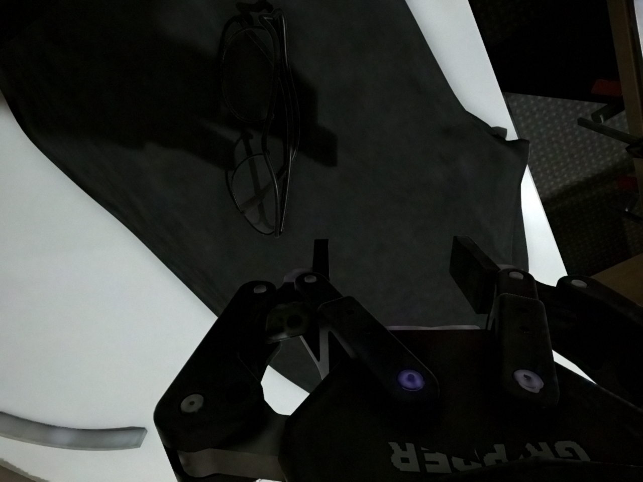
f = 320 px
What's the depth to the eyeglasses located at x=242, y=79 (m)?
0.188
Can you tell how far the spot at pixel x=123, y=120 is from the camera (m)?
0.207
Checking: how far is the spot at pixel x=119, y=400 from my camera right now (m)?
0.374
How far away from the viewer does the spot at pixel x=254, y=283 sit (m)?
0.117
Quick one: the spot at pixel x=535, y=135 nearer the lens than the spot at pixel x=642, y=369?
No.
